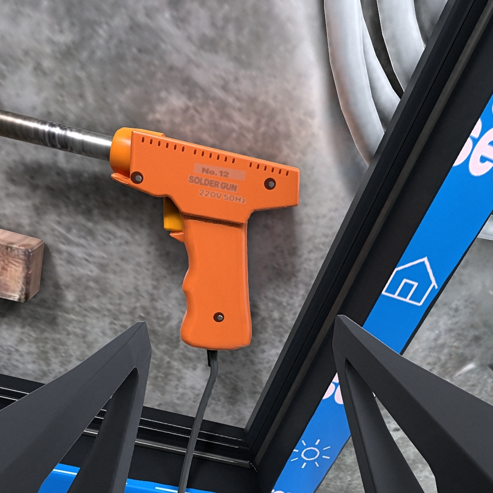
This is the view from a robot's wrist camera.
The lateral move that lines the hand up with the white hose coil at (363, 89) is 0.064 m to the right.
To be level with the white hose coil at (363, 89), the gripper must still advance 0.102 m.
In the gripper's camera frame, the direction toward the white hose coil at (363, 89) is up.
To line up with the spot at pixel (13, 76), the gripper must shift left.
